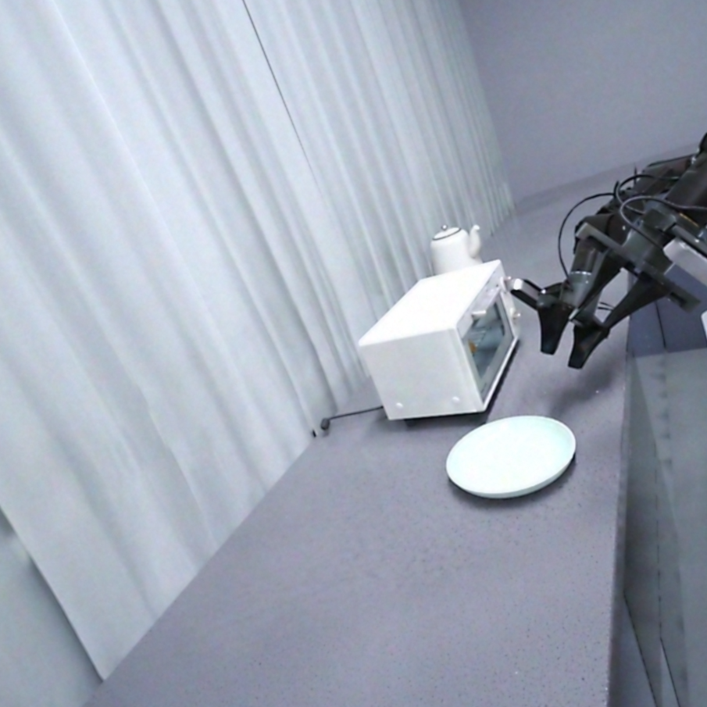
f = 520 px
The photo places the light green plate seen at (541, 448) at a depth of 81.1 centimetres.
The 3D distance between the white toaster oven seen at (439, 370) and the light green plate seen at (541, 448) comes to 21.9 centimetres.
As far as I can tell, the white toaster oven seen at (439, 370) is 93.0 centimetres from the camera.
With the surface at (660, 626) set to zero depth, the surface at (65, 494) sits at -21.2 centimetres.
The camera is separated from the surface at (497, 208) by 261.6 centimetres.
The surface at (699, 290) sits 233.9 centimetres from the camera.
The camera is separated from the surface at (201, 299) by 96.5 centimetres.
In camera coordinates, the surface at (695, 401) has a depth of 211.7 centimetres.
